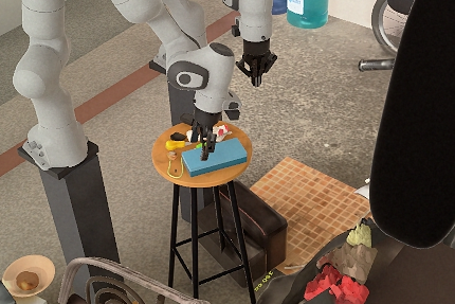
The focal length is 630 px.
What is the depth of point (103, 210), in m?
2.118
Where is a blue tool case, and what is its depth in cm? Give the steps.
Pixel: (223, 157)
Edge pixels: (184, 165), (244, 149)
Apparent size = √((244 − 184)² + (165 − 149)²) = 62 px
Real size ≈ 18.6 cm
Depth = focal length × real size / apparent size = 630 × 18.6 / 62 = 189.0 cm
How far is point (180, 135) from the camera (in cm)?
200.2
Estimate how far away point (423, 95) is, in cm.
142.9
